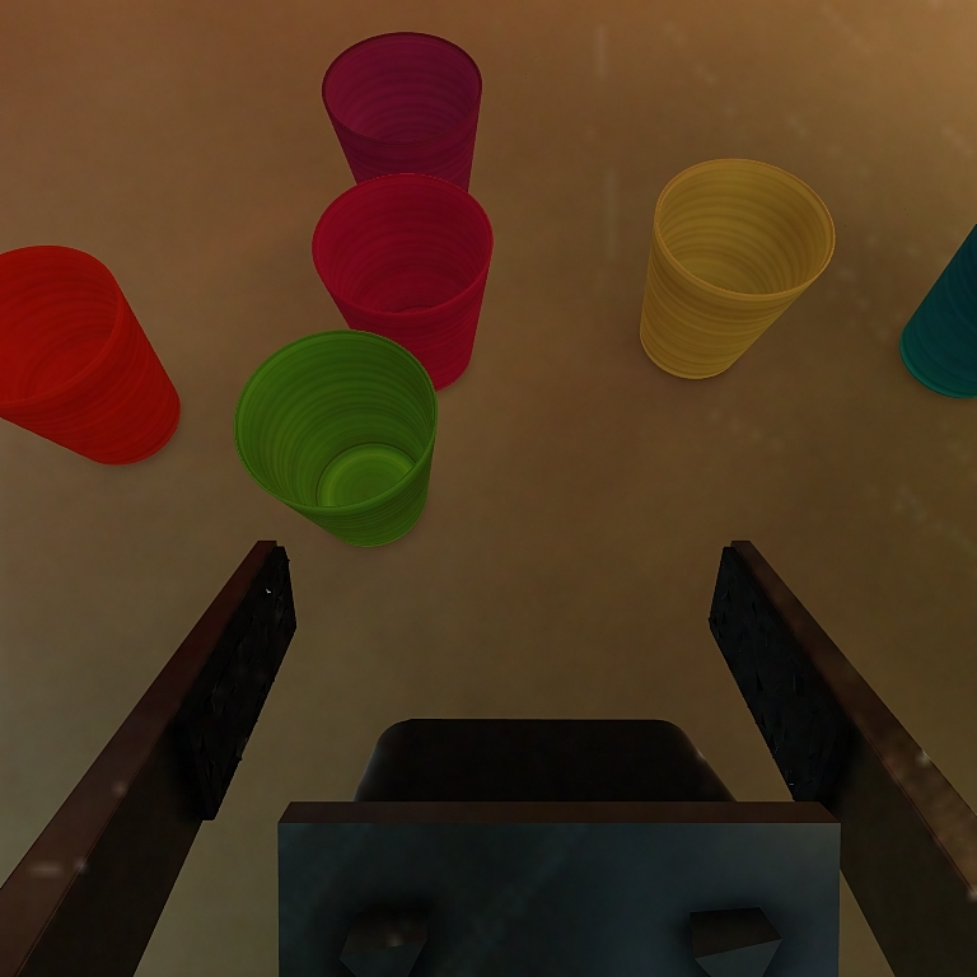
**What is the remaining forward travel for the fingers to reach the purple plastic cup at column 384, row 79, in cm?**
27.2 cm.

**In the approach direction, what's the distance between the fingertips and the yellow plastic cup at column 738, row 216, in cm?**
21.5 cm.

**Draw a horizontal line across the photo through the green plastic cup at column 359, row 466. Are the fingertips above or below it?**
Below.

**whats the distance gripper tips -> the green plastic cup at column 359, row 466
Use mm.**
190 mm.

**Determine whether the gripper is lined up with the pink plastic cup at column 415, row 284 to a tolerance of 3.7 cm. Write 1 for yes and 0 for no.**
0

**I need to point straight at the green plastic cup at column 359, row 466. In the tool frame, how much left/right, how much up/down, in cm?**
6.7 cm to the left, 4.5 cm down.

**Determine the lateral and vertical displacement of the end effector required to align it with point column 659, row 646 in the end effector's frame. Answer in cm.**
7.3 cm to the right, 10.6 cm down.

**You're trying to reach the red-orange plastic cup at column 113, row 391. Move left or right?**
Left.

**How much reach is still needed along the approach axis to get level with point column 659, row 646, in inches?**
4.3 in.

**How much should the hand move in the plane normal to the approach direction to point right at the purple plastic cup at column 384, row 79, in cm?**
5.7 cm to the left, 13.0 cm up.

